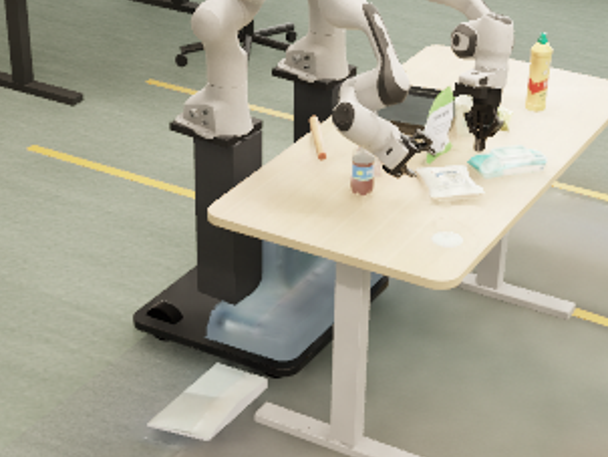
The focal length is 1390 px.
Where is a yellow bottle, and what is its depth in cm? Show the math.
Location: (538, 61)
Opposite edges: (534, 112), (542, 44)
Size in the image = √((542 - 534)² + (112 - 44)²) = 68 px
Physical size ≈ 20.2 cm
Distance from the camera = focal length × physical size / size in the image = 1390 × 20.2 / 68 = 412.9 cm
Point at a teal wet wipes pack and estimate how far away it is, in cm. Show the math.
Location: (516, 156)
Opposite edges: (469, 165), (545, 156)
Size in the image = √((545 - 469)² + (165 - 156)²) = 77 px
Physical size ≈ 20.5 cm
Distance from the camera = focal length × physical size / size in the image = 1390 × 20.5 / 77 = 370.1 cm
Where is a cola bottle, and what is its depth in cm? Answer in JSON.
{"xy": [361, 156], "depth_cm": 353.3}
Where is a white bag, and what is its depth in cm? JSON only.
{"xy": [449, 186], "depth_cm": 358.3}
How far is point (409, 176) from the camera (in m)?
3.582
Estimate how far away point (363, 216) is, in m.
3.507
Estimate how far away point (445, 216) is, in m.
3.514
